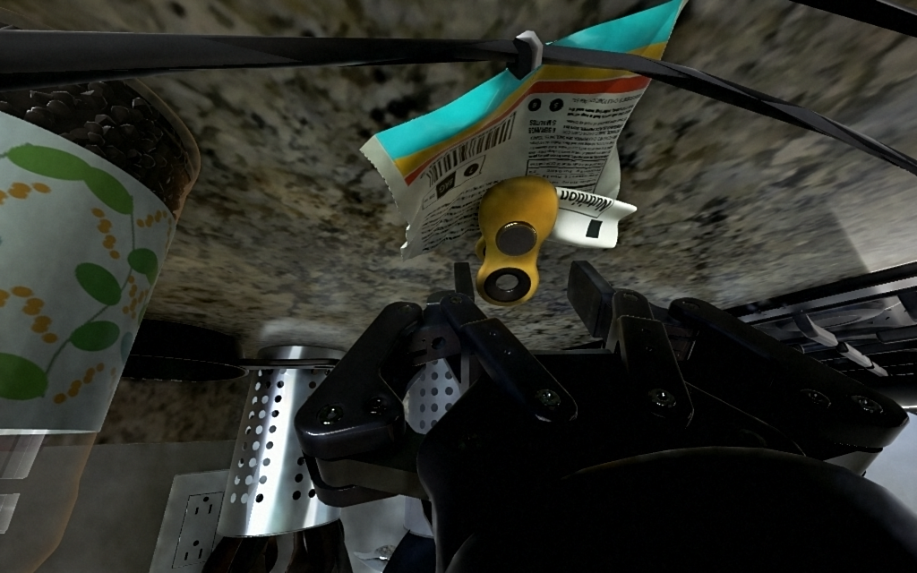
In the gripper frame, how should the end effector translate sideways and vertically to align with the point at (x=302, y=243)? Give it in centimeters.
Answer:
Move 11.8 cm left and 1.1 cm up.
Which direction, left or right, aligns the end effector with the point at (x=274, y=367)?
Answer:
Left, I think.
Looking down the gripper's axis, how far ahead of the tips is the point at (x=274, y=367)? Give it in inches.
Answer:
Looks like 4.8 in.
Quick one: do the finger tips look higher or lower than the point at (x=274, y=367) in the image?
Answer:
In the image, the finger tips appear higher than the point at (x=274, y=367).
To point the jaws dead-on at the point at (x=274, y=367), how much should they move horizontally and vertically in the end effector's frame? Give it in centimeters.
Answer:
Shift 22.3 cm left and 16.0 cm down.
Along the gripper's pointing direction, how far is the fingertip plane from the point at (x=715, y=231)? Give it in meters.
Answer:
0.020 m more.
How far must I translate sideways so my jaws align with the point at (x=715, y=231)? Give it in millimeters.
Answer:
Around 112 mm right.
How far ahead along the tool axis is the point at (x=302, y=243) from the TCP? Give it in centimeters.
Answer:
2.3 cm from the fingertips.
